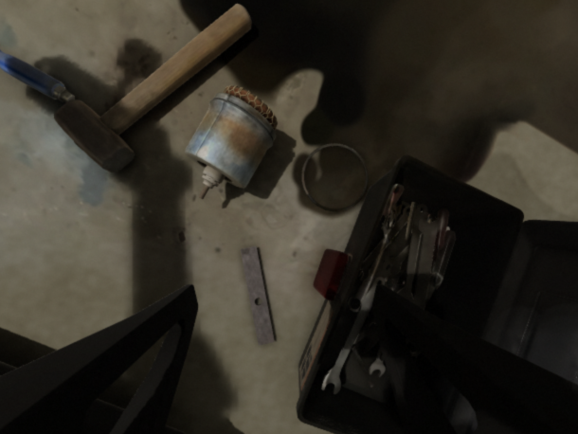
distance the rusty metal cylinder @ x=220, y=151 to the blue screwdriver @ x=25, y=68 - 12 inches
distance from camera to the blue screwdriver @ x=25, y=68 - 14 inches
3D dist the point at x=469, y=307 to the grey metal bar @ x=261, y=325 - 11 inches
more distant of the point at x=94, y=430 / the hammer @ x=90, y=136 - The hammer @ x=90, y=136
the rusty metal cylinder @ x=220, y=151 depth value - 12 inches
